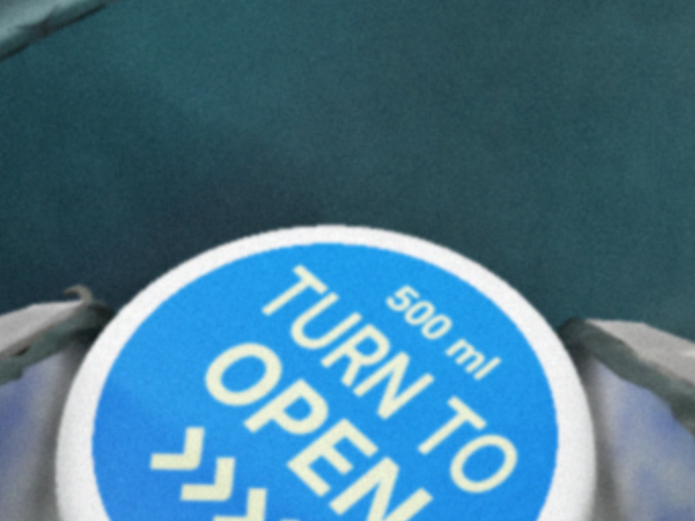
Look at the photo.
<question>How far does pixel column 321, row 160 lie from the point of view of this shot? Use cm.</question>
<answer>Approximately 13.5 centimeters.</answer>
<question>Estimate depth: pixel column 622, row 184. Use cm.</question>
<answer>Around 14.7 centimeters.</answer>
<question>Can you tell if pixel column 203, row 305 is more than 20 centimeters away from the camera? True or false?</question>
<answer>False</answer>
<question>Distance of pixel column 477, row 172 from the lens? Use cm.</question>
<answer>It's 14.3 centimeters away.</answer>
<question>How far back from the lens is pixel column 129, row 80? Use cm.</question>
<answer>Roughly 11.8 centimeters from the viewpoint.</answer>
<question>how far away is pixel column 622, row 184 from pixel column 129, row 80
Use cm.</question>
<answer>Just about 5.3 centimeters.</answer>
